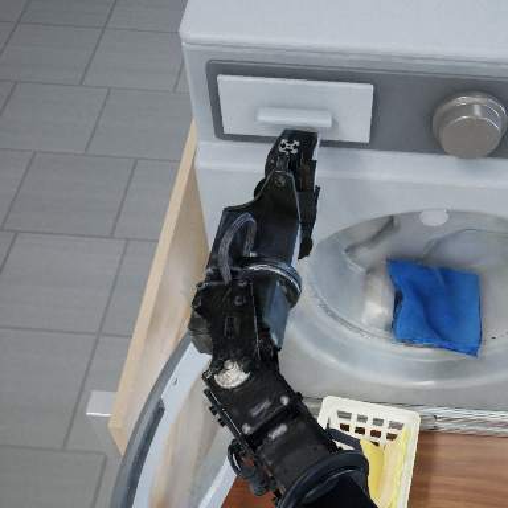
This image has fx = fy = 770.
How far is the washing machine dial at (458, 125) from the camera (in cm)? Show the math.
True span ≈ 4.9 cm
Edge pixels: (431, 125), (506, 125)
Apparent span = 506 - 431 = 75 px
Distance from the camera = focal length * true span / apparent span = 770 * 4.9 / 75 = 50.3 cm
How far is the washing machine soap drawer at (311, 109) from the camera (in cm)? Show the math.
True span ≈ 10.0 cm
Edge pixels: (221, 103), (371, 113)
Apparent span = sqrt((371 - 221)^2 + (113 - 103)^2) = 150 px
Distance from the camera = focal length * true span / apparent span = 770 * 10.0 / 150 = 51.3 cm
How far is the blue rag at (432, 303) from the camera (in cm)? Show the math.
True span ≈ 8.4 cm
Edge pixels: (426, 345), (439, 267)
Apparent span = sqrt((439 - 426)^2 + (345 - 267)^2) = 79 px
Distance from the camera = focal length * true span / apparent span = 770 * 8.4 / 79 = 81.9 cm
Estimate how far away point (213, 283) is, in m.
0.412
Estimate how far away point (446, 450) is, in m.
0.818
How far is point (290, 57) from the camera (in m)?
0.484
